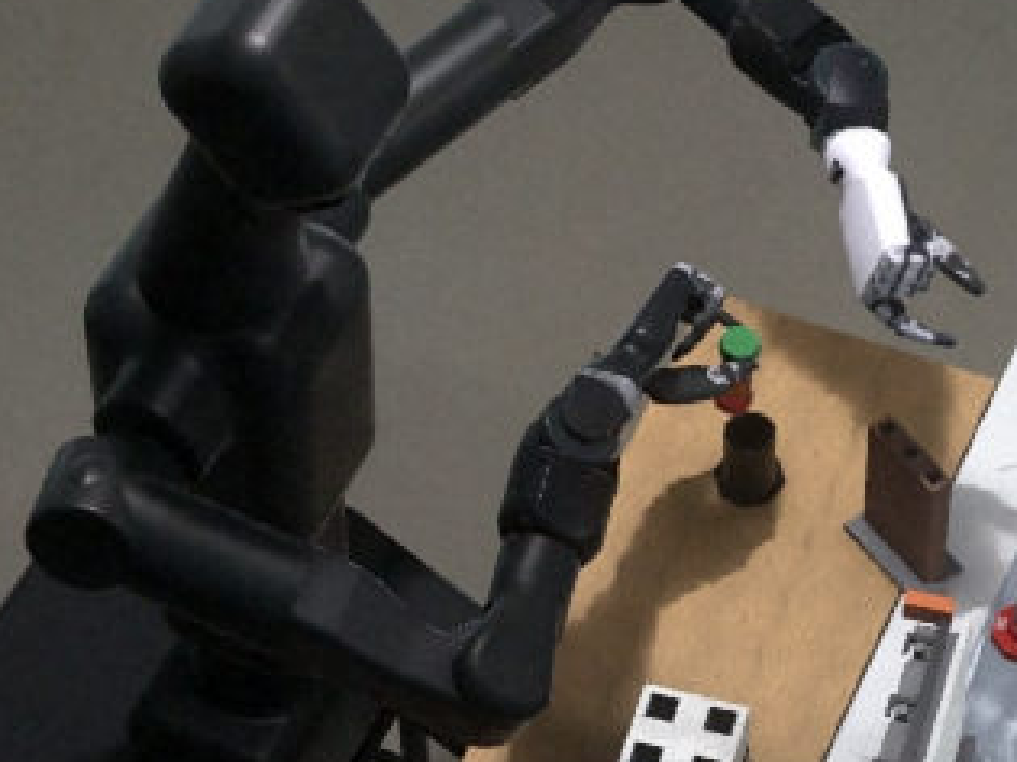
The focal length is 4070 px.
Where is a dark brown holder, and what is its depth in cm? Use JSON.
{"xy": [918, 489], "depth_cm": 343.8}
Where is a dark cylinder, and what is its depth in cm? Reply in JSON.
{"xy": [757, 463], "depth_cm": 355.4}
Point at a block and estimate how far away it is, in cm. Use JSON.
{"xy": [682, 731], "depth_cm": 336.8}
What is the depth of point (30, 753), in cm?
381.1
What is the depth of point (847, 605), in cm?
352.3
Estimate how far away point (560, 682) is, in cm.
348.5
